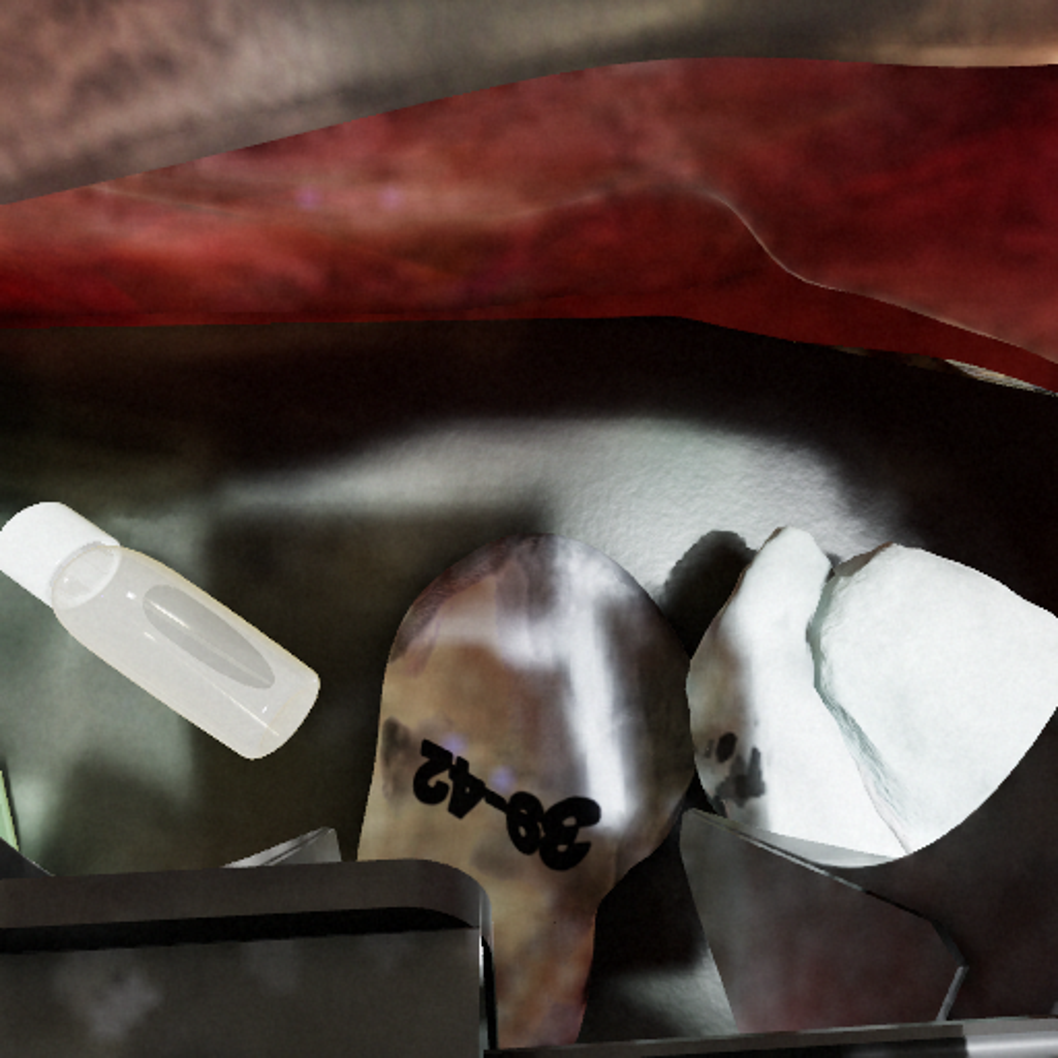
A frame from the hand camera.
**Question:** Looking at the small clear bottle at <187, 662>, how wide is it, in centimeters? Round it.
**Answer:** 3 cm

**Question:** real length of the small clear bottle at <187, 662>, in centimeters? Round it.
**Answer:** 8 cm

